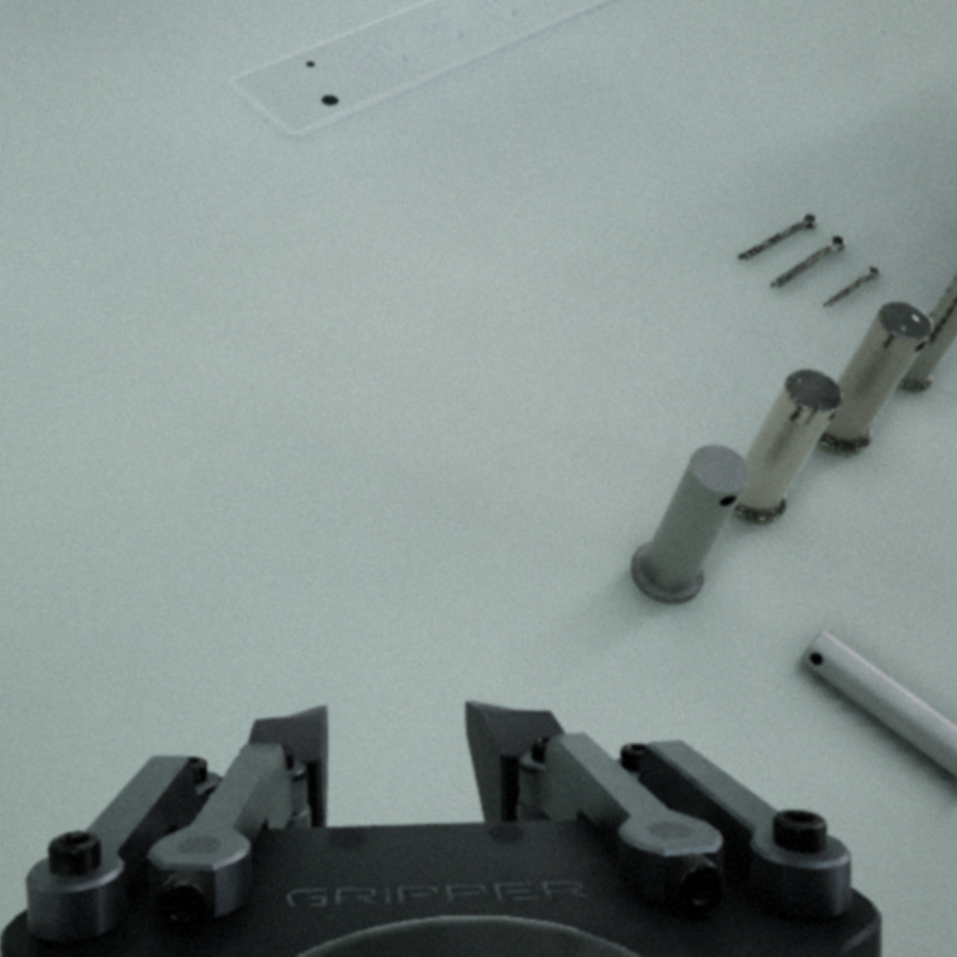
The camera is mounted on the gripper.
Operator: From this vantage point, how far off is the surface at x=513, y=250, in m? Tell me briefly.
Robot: Looks like 0.504 metres.
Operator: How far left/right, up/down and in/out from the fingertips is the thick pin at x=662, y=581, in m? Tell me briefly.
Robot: Move the gripper 0.102 metres to the right, 0.001 metres up and 0.155 metres forward.
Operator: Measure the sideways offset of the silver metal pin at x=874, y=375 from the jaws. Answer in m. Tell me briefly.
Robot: Something like 0.187 metres to the right.
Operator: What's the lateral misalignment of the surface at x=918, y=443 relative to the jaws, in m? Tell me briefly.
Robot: Just about 0.224 metres to the right.
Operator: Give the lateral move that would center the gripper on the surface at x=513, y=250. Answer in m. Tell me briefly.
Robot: Probably 0.067 metres to the right.
